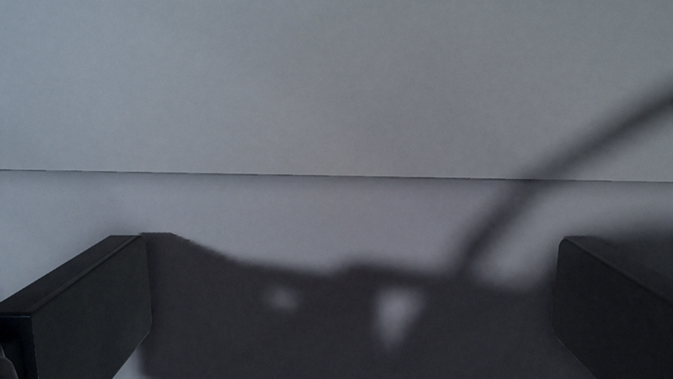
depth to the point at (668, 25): 92 mm
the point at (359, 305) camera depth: 108 mm
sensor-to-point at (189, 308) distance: 107 mm
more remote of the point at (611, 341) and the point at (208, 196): the point at (208, 196)
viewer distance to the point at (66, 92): 92 mm
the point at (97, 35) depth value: 90 mm
